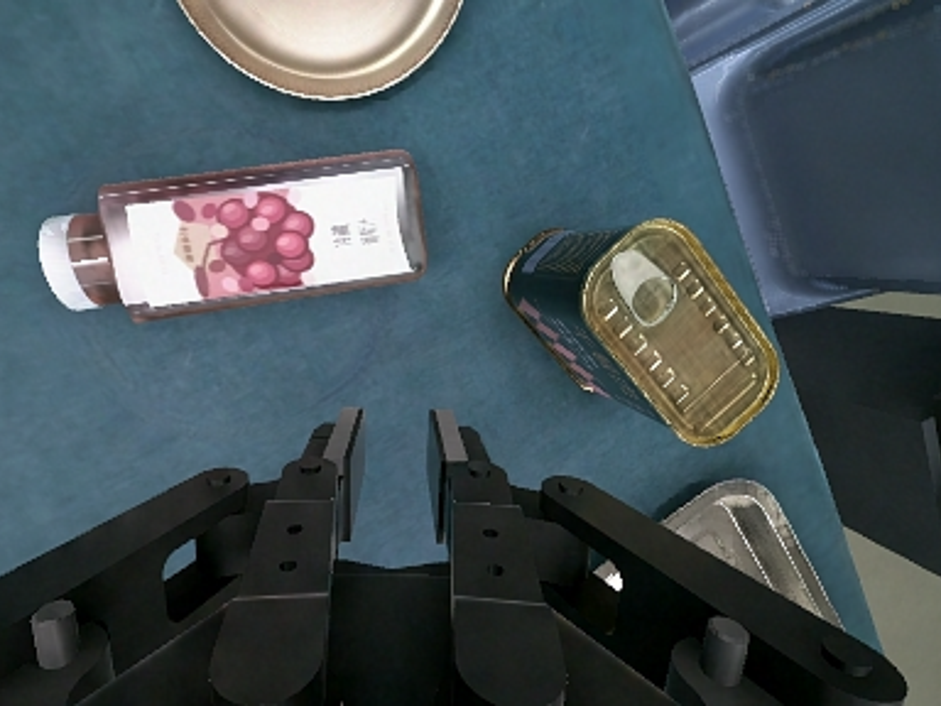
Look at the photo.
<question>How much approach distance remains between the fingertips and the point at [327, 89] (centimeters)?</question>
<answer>Approximately 12.6 cm</answer>
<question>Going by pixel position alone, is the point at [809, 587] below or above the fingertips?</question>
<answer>Below</answer>
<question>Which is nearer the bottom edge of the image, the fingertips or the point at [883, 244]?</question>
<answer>The fingertips</answer>
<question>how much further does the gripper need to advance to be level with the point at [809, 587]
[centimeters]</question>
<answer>Approximately 14.9 cm</answer>
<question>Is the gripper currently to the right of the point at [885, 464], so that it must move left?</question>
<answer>No</answer>
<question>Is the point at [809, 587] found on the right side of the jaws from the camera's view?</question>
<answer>Yes</answer>
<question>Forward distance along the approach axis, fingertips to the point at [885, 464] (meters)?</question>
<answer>Approximately 0.219 m</answer>
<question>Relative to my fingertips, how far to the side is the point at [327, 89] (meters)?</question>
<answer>0.034 m to the left</answer>
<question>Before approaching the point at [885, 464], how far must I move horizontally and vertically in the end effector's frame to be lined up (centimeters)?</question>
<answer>36.9 cm to the right, then 11.6 cm down</answer>
